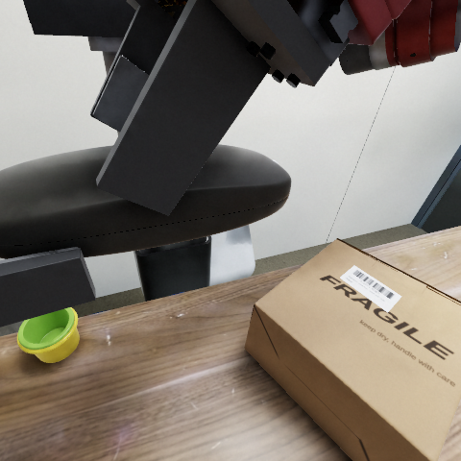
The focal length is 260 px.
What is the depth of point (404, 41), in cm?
28.1
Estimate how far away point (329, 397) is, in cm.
21.1
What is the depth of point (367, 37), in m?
0.064
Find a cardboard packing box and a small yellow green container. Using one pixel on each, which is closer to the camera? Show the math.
Cardboard packing box: pixel (339, 353), depth: about 20.8 cm
Small yellow green container: pixel (50, 353), depth: about 26.4 cm
Compare the depths: 20.8 < 26.4
Closer to the camera: cardboard packing box
